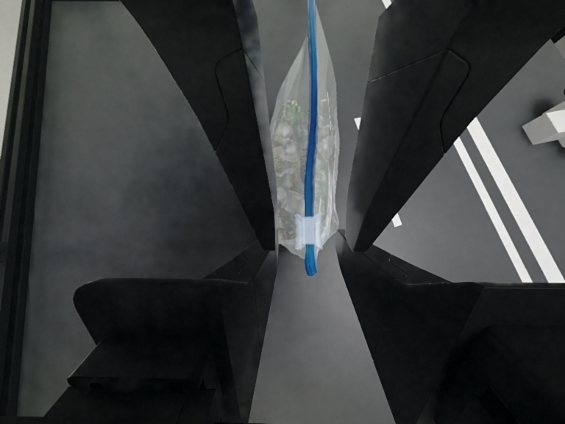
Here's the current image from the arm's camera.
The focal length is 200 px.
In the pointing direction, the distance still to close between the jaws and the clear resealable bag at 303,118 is 28 mm.
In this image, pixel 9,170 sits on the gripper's left.
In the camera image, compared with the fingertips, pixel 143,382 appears lower.
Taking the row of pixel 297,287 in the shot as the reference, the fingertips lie above it.
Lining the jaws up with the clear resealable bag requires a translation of 2 mm left and 62 mm up.
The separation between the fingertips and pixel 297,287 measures 122 mm.
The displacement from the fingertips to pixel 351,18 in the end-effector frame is 86 mm right, 213 mm up and 306 mm forward.
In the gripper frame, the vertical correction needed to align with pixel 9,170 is 12 mm up.
